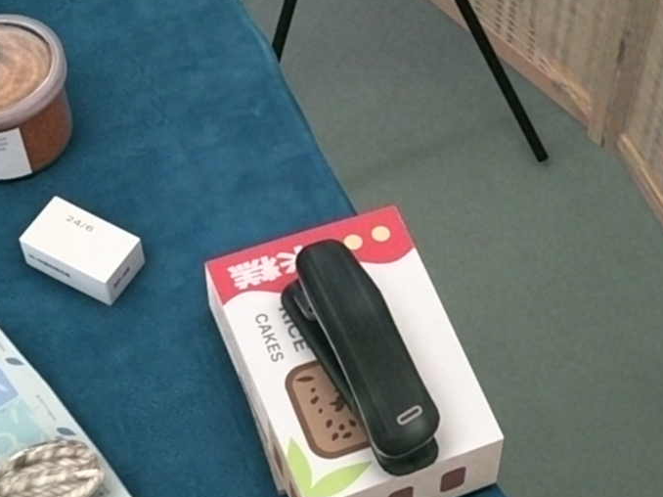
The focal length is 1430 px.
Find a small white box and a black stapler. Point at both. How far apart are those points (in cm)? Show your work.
Small white box: at (95, 251), depth ≈ 84.2 cm
Black stapler: at (343, 303), depth ≈ 72.4 cm
Difference in the image plane ≈ 15.0 cm
Depth difference = 84.2 - 72.4 = 11.8 cm
Straight-line distance = sqrt(difference in the image plane^2 + depth difference^2) = sqrt(15.0^2 + 11.8^2) = 19.1 cm
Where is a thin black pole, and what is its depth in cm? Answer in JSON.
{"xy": [531, 133], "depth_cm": 192.4}
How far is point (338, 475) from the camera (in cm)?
72.3
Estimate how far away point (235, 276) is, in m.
0.792
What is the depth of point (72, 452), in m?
0.731
